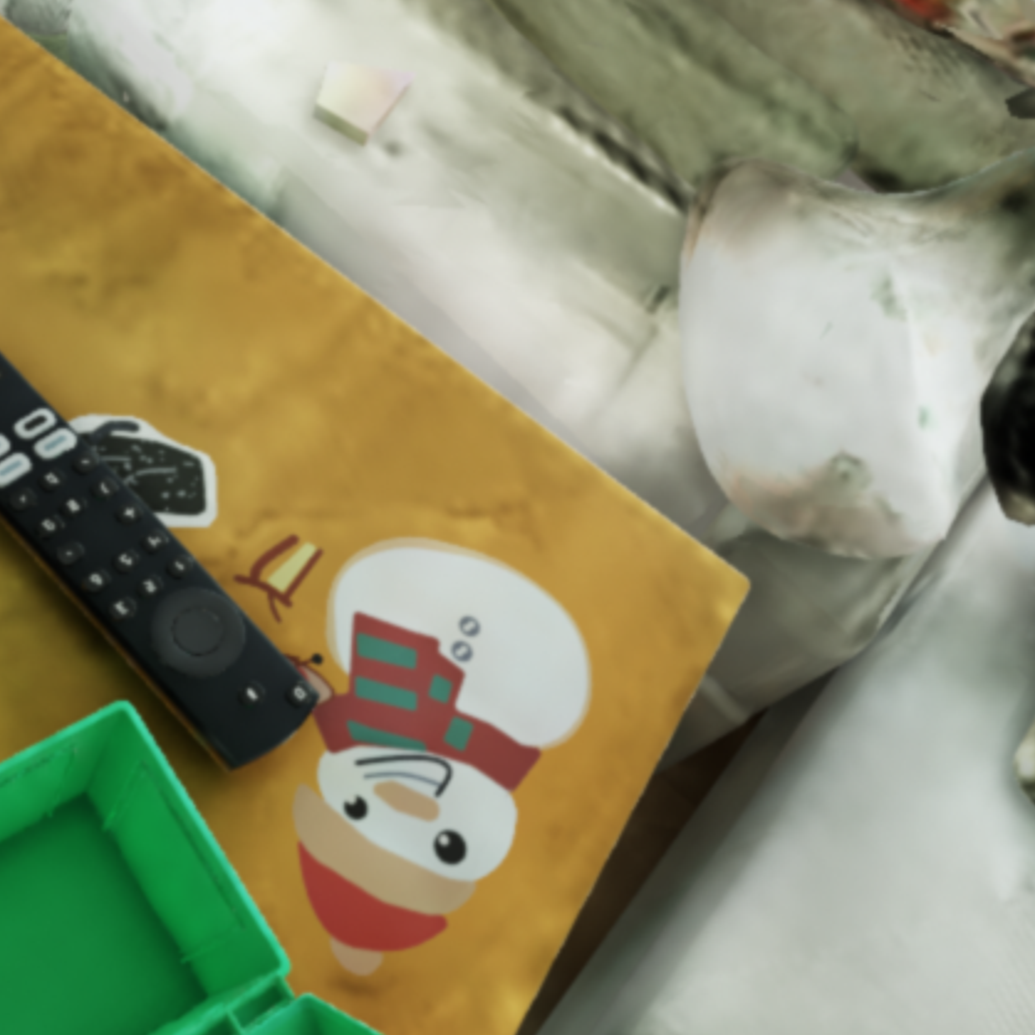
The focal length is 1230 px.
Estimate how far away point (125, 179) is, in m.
0.451
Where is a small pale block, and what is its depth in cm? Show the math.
Position in the image: (340, 100)
Edges: (319, 90), (393, 110)
Span in the image = √((393 − 319)² + (110 − 90)²) = 77 px
Physical span ≈ 8.0 cm
Distance = focal length × physical span / span in the image = 1230 × 8.0 / 77 = 127.8 cm
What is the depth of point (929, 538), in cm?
103.3
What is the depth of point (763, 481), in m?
1.111
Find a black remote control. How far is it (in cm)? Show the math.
Position in the image: (16, 441)
Edges: (67, 593), (153, 514)
Span in the image = √((153 − 67)² + (593 − 514)²) = 117 px
Physical span ≈ 3.7 cm
Distance = focal length × physical span / span in the image = 1230 × 3.7 / 117 = 38.9 cm
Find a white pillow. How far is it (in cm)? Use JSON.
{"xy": [862, 290], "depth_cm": 109.8}
